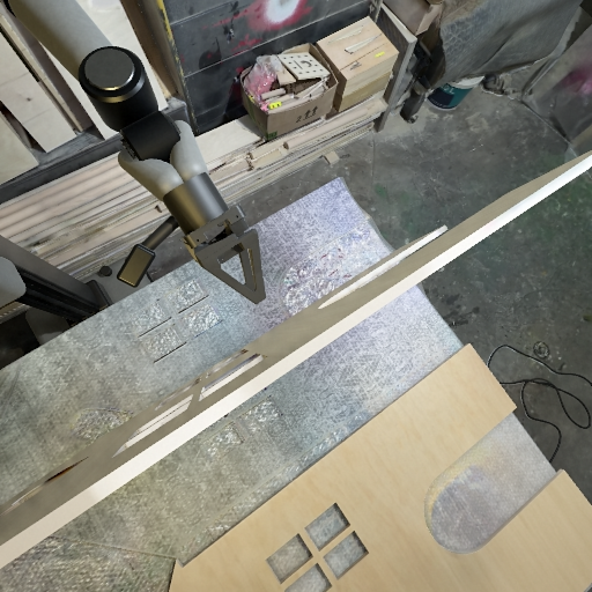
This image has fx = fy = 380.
Out of the house shaped plywood panel near (249, 382) and the light tan box near (350, 81), closest to the camera is the house shaped plywood panel.
The spot at pixel (224, 348) has a depth from the camera of 97.3cm.
The picture puts the brown cardboard box near (320, 104) at a depth of 147.0cm.
Of the spot at pixel (91, 134) and the spot at pixel (442, 337), nearest the camera position is the spot at pixel (442, 337).
